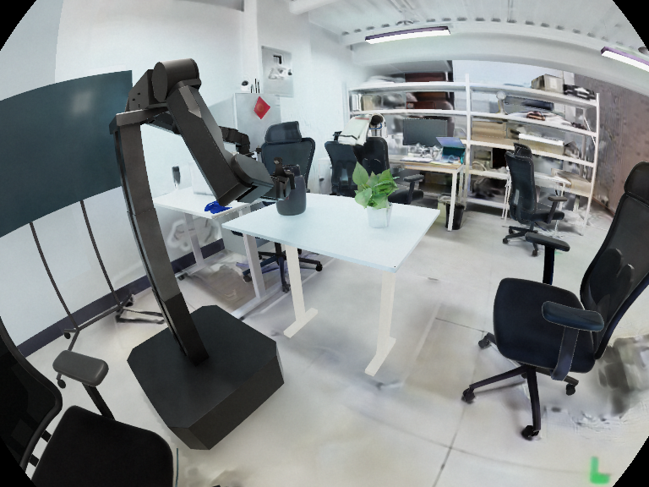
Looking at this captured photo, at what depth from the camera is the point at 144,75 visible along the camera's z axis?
54.1 cm

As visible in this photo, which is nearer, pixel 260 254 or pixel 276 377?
pixel 276 377

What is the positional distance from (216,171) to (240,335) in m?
0.845

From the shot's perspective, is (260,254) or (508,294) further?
(260,254)

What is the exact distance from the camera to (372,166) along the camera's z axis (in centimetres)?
231.9

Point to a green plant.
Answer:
[377, 220]

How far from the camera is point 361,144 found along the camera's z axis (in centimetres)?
211.8

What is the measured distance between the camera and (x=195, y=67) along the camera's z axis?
540 millimetres

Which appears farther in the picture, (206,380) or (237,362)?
(237,362)

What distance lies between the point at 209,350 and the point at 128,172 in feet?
2.682

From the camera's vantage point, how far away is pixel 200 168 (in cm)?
56.4

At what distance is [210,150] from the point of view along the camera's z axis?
21.25 inches

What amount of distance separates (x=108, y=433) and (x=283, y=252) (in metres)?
1.827

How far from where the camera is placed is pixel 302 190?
1.100 m

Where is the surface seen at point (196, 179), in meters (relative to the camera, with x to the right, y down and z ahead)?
(-0.902, -0.449, 1.642)

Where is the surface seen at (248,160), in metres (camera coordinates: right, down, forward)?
(-0.192, -0.209, 0.611)

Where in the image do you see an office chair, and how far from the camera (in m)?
(523, 329), 0.727 m

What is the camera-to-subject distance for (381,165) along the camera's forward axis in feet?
7.368

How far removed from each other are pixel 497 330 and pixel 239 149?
4.675 feet
